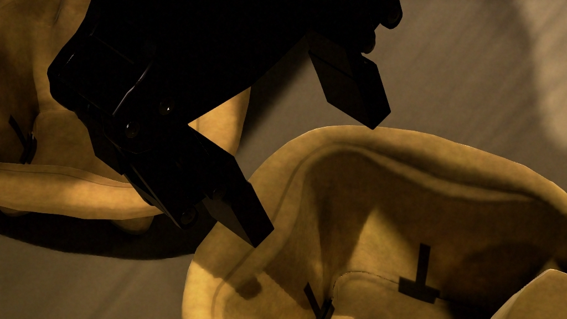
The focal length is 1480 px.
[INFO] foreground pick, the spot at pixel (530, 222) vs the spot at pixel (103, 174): the spot at pixel (530, 222)
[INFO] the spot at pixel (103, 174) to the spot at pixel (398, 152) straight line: 12.3 cm
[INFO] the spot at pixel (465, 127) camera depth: 54.3 cm
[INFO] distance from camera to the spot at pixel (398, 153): 44.4 cm
